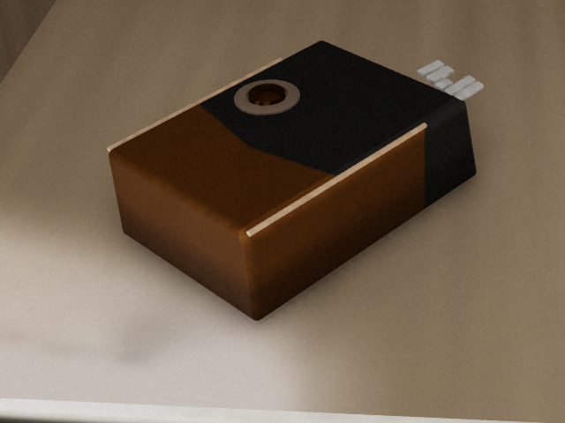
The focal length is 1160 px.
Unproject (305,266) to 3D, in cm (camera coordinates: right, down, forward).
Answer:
(0.6, 1.4, 29.7)

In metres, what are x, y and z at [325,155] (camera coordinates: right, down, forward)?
(0.011, -0.015, 0.301)

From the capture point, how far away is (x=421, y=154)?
0.314m

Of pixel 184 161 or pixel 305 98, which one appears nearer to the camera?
pixel 184 161

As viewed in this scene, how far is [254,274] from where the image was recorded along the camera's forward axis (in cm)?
28.4

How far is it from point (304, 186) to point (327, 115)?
0.034 m

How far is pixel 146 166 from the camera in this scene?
0.303 m

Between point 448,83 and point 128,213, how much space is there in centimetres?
9.7

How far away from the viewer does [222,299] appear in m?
0.300

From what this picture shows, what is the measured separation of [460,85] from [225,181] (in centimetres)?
7.6

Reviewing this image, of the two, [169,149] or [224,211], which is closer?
[224,211]

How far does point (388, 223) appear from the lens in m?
0.316

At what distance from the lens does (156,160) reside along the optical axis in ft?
0.999

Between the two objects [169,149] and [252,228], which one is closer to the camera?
[252,228]

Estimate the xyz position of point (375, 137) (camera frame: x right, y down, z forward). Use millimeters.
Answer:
(25, -20, 306)

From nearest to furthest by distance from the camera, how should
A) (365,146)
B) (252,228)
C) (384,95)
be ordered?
(252,228) < (365,146) < (384,95)

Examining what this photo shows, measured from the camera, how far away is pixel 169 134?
12.39 inches

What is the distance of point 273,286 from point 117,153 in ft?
0.187

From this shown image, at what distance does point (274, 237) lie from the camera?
0.284 m

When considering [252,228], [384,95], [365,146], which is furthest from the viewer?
[384,95]

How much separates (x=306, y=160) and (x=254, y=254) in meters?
0.033

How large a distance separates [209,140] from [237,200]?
0.097 feet

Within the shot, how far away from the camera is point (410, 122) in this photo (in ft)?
1.020
